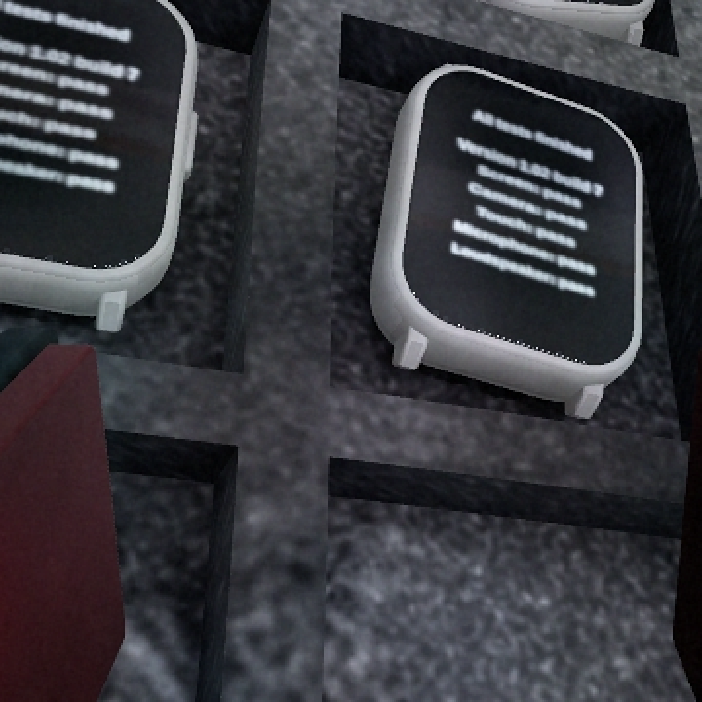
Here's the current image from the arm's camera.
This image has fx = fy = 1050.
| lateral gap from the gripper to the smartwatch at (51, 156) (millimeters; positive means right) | -42 |
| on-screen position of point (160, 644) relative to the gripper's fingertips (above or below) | below |
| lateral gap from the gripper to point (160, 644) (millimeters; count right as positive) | -27 |
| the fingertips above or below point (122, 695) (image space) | above |
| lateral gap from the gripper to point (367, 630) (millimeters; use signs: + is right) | -4 |
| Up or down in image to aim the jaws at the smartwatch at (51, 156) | up |
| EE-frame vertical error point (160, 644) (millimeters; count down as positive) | 36 |
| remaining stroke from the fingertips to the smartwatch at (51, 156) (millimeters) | 58 |
